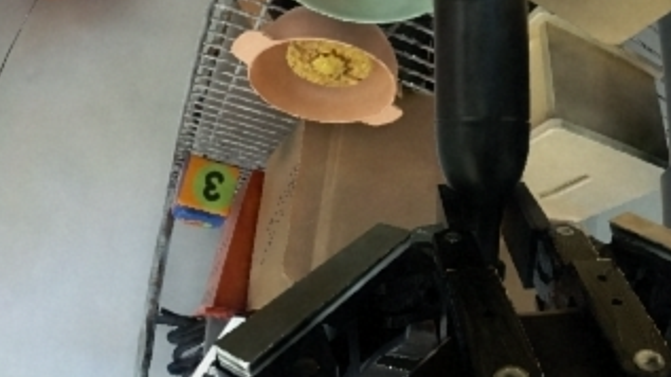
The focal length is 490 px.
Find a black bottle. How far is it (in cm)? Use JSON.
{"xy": [464, 37], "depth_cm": 14.9}
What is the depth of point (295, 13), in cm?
34.1
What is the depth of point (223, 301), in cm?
57.8
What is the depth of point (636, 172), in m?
0.353
